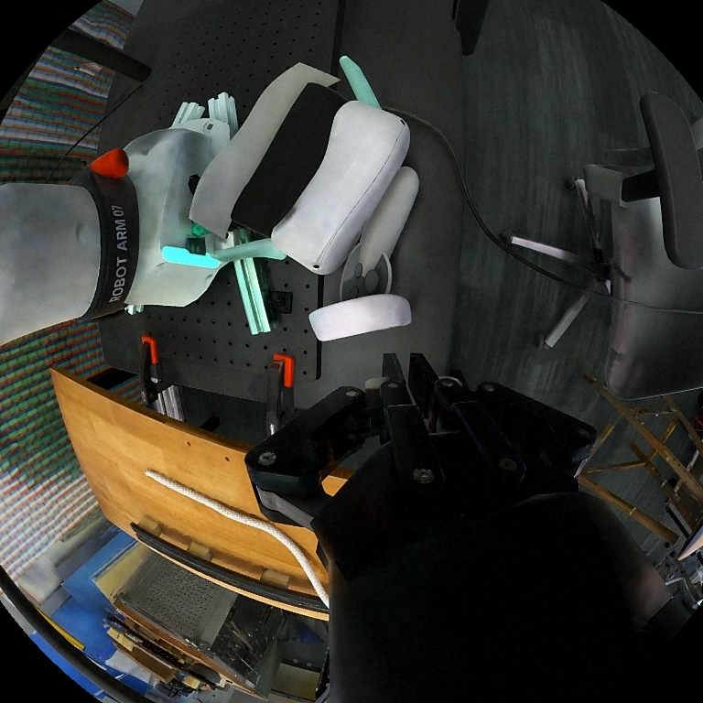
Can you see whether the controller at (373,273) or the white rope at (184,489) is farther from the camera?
white rope
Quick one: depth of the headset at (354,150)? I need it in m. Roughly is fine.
0.19
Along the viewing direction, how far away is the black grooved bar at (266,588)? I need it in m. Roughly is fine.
0.47
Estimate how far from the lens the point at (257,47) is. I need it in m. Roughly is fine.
0.23
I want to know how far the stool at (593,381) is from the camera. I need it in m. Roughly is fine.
0.90
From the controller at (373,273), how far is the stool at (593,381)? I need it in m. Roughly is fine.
1.16
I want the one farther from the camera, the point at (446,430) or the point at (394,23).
point at (394,23)
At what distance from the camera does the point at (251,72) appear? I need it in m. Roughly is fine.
0.24
